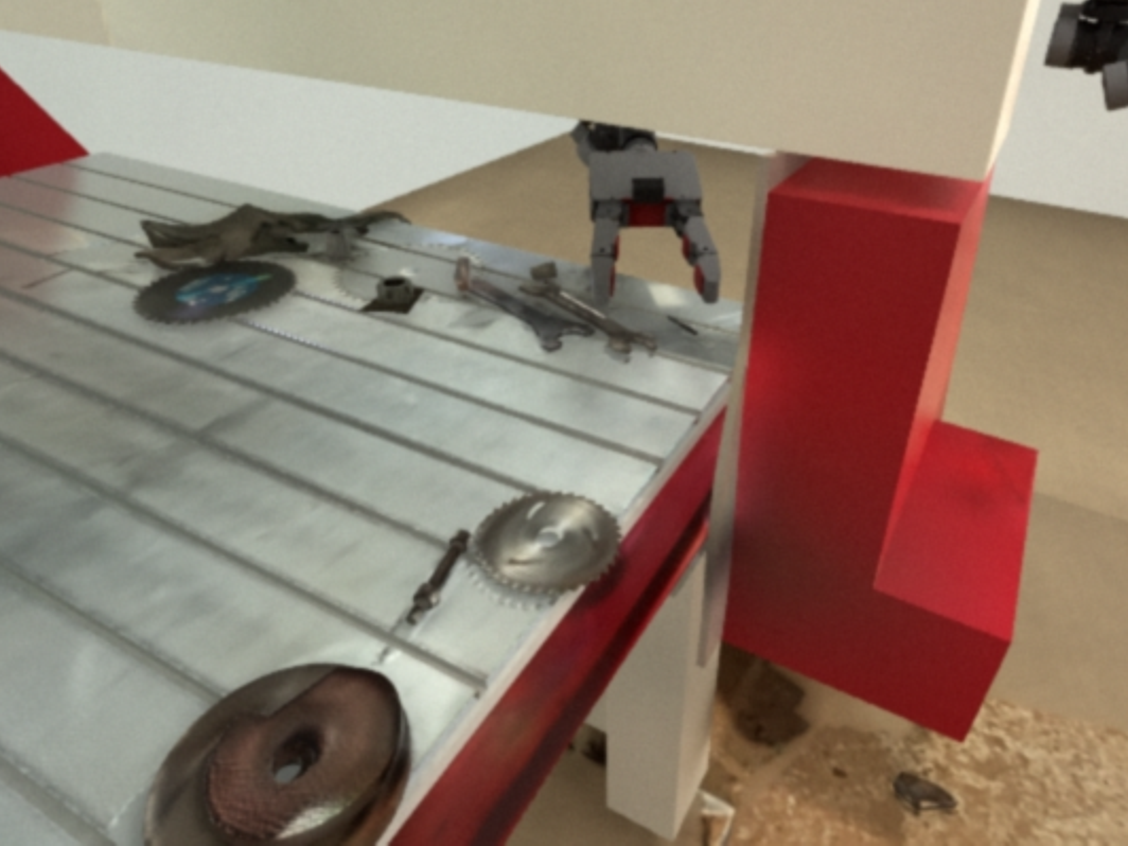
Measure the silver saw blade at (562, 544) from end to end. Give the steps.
Actual size ~ 11.6 cm
Endpoints: (477, 532), (618, 553)
Size in the image = sqrt((618 - 477)**2 + (553 - 532)**2) = 143 px
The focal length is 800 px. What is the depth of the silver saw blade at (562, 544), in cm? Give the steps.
Distance = focal length * actual size / size in the image = 800 * 11.6 / 143 = 64.9 cm
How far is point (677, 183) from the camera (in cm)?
104.3
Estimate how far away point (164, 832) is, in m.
0.428
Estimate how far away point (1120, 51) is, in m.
1.176
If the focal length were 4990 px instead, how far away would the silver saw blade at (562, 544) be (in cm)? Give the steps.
Distance = focal length * actual size / size in the image = 4990 * 11.6 / 143 = 404.8 cm
